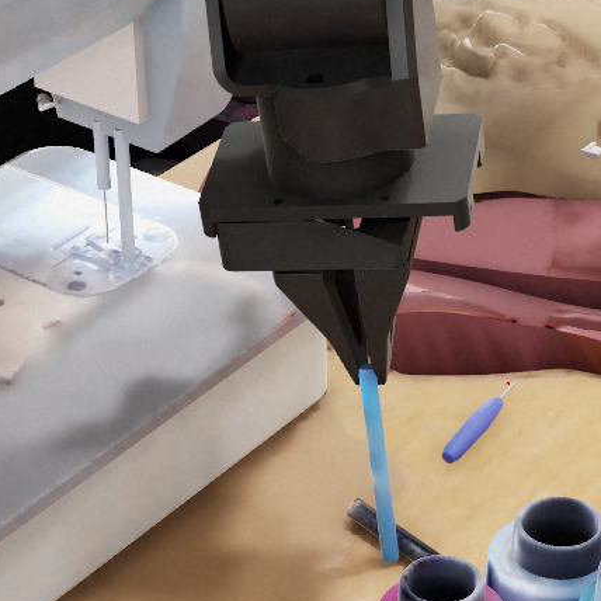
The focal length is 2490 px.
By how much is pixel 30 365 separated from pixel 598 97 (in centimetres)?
35.8

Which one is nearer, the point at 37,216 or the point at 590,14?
the point at 37,216

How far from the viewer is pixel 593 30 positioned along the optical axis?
4.139ft

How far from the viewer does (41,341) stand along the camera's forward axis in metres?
1.029

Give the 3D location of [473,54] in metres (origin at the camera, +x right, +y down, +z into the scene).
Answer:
(0.088, -0.124, 1.256)

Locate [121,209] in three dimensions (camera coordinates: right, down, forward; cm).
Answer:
(-7.6, -3.9, 106.1)

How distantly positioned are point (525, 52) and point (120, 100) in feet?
0.994

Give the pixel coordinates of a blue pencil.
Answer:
(378, 462)

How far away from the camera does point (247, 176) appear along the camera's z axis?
3.105 ft

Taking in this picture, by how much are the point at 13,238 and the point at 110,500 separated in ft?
0.510

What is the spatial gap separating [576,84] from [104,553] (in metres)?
0.378

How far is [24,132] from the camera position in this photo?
183.4 centimetres

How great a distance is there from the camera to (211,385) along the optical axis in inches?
39.73

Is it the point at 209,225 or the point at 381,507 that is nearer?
the point at 209,225

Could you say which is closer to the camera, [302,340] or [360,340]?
[360,340]

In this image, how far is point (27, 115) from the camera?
180.9cm

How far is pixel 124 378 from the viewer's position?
1005mm

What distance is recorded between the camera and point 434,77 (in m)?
0.930

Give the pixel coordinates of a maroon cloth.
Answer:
(523, 333)
